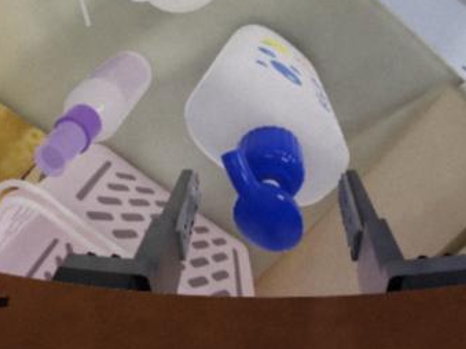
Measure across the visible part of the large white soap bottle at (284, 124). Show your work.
Actual span ~ 8.3 cm
Endpoints: (207, 71), (346, 167)
Apparent span = sqrt((346 - 207)**2 + (167 - 71)**2) = 169 px
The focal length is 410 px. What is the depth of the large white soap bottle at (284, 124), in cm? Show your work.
Depth = focal length * actual span / apparent span = 410 * 8.3 / 169 = 20.1 cm
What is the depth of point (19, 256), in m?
0.327
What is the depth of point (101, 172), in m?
0.312
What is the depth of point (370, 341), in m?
0.079
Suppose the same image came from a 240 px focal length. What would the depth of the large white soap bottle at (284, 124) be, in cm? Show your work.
Depth = focal length * actual span / apparent span = 240 * 8.3 / 169 = 11.8 cm
